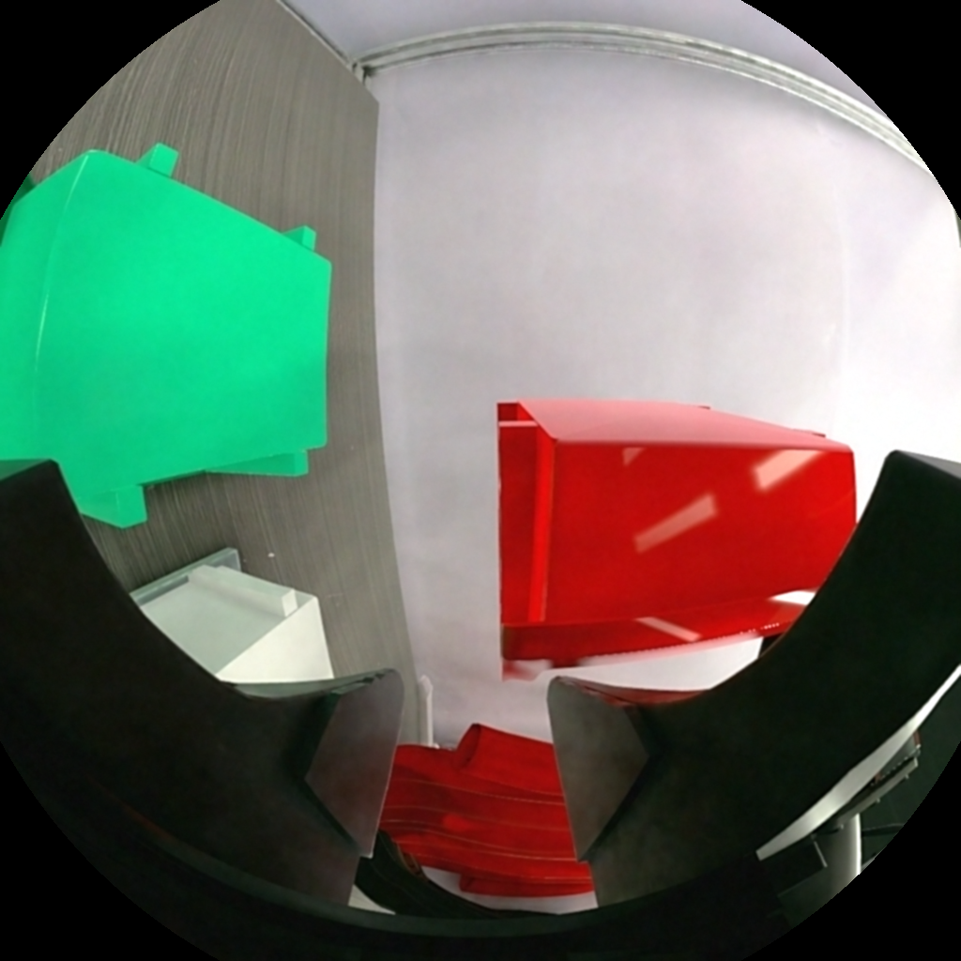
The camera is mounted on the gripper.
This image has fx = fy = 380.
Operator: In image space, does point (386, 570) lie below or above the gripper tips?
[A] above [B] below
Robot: A
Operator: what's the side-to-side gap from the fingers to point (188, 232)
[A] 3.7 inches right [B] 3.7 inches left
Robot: B
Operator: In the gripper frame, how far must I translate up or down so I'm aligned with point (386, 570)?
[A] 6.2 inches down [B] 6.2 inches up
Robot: A
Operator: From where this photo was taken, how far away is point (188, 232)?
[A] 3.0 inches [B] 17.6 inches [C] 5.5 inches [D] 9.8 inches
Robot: A
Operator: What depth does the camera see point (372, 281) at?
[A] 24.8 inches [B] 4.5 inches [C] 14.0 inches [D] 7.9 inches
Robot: C
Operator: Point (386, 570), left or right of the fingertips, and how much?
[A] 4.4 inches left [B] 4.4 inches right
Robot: A
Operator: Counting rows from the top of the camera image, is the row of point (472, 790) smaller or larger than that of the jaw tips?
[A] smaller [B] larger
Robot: B
